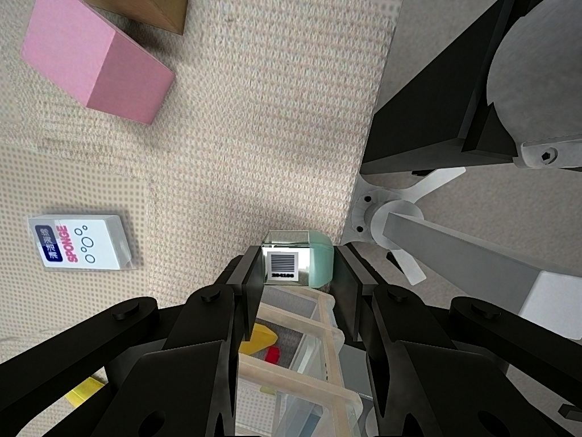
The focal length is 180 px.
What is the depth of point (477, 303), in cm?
4.5
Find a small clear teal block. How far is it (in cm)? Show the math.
Position in the image: (281, 248)
Opposite edges: (285, 230), (285, 286)
Size in pixels = 286 − 230 = 56 px
Physical size ≈ 2.9 cm
Depth = focal length × physical size ÷ size in pixels = 180 × 2.9 ÷ 56 = 9.3 cm
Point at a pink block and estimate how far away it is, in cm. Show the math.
Position in the image: (62, 35)
Opposite edges: (69, 94), (119, 28)
Size in pixels = √((119 − 69)² + (94 − 28)²) = 83 px
Physical size ≈ 7.4 cm
Depth = focal length × physical size ÷ size in pixels = 180 × 7.4 ÷ 83 = 16.0 cm
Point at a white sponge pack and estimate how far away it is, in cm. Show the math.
Position in the image: (105, 247)
Opposite edges: (81, 208), (81, 271)
Size in pixels = 271 − 208 = 63 px
Physical size ≈ 9.4 cm
Depth = focal length × physical size ÷ size in pixels = 180 × 9.4 ÷ 63 = 26.9 cm
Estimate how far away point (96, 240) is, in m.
0.25
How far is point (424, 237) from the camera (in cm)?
40.4
